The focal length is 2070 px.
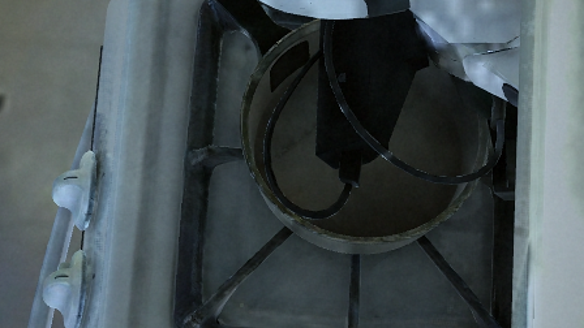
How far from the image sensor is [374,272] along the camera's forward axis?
56.56 inches

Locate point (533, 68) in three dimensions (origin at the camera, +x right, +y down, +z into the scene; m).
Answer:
(0.088, -0.035, 0.754)

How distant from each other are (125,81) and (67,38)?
3.379ft

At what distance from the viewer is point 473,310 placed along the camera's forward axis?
1.373 m

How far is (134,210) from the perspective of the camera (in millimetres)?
1403

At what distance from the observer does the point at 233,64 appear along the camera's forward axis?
1477mm

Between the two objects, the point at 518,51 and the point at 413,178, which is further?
the point at 413,178

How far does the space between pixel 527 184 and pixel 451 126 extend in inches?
26.33

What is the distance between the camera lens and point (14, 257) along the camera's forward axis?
235.3 cm

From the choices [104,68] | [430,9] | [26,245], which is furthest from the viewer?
[26,245]

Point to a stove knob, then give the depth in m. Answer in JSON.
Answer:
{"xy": [71, 303], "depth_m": 1.442}

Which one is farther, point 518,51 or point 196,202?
point 196,202

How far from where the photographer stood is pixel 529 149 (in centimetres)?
74.5

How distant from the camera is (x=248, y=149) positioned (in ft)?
4.405

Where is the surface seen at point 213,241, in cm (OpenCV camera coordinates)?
(-5.4, 5.3, 142.2)

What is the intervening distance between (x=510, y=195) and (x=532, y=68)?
0.461m

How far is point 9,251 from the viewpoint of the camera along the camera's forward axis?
2.355m

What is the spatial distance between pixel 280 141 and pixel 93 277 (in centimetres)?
16.3
